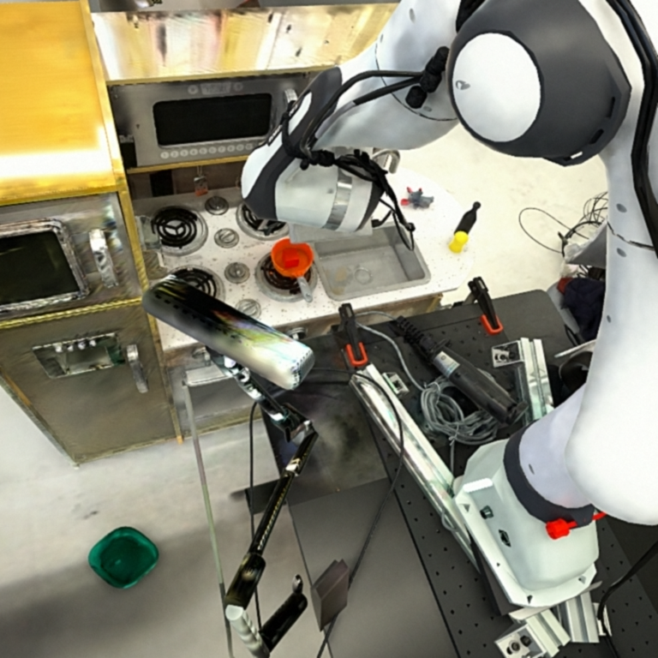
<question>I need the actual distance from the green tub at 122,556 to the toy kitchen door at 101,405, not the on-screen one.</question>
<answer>approx 44.3 centimetres</answer>
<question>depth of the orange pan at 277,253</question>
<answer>Somewhere near 117.5 centimetres.</answer>
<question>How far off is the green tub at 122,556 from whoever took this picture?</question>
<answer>Close to 136.4 centimetres.</answer>
